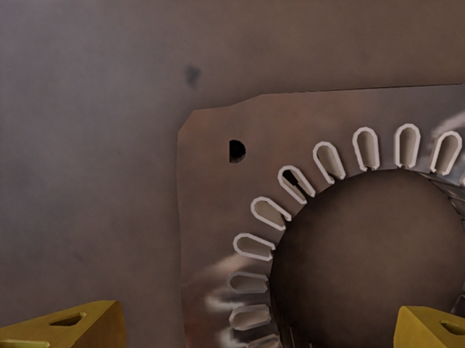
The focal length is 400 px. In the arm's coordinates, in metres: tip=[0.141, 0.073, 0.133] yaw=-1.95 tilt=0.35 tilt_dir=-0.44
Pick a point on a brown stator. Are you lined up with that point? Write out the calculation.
Brown stator: at (277, 128)
Where the gripper would land: (251, 252)
Error right in the image ~ 0.008 m
Error up in the image ~ 0.044 m
Image right, in the arm's axes = (cos(yaw), sin(yaw)) = (cos(-1.95), sin(-1.95)) = (-0.370, -0.929)
Image up, in the arm's axes = (-sin(yaw), cos(yaw)) = (0.929, -0.370)
Move = error right * image right + error up * image up = 0.008 * (-0.370, -0.929) + 0.044 * (0.929, -0.370) = (0.038, -0.024) m
Target = tip + move = (0.141, 0.073) + (0.038, -0.024) = (0.179, 0.049) m
Distance to move = sqrt(0.038**2 + (-0.024)**2) = 0.045 m
Lined up (within 0.02 m)? 0.045 >= 0.02, so no
